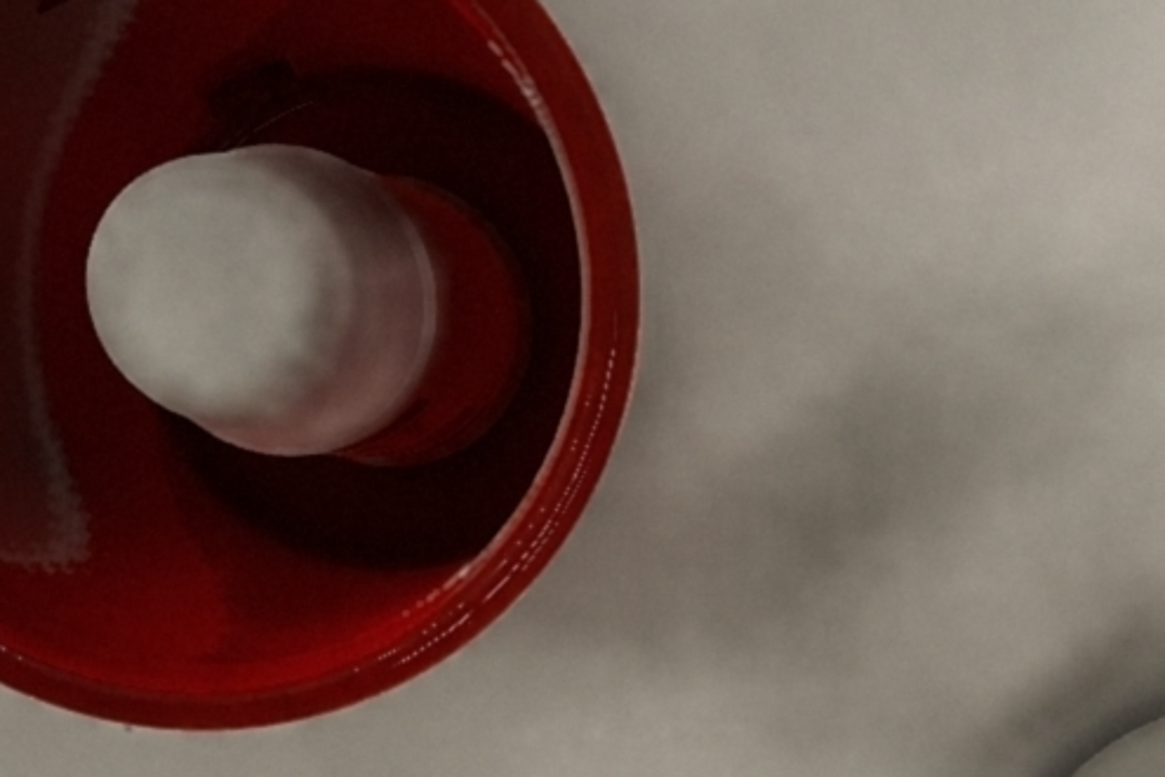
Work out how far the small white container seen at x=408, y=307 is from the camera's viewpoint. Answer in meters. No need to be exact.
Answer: 0.15 m
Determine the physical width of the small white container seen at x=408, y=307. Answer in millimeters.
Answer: 36 mm
